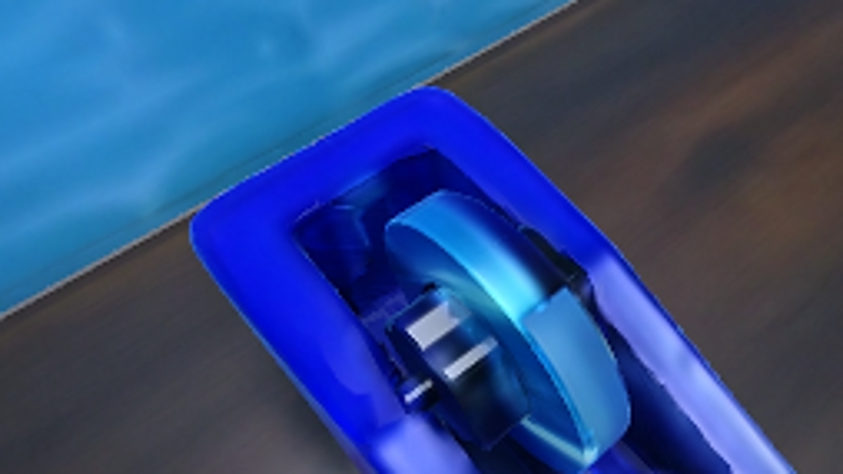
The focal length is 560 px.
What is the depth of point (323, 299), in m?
0.085
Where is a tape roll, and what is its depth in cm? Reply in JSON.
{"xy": [486, 353], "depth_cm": 7.2}
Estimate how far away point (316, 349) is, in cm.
8.1
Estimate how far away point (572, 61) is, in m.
0.228
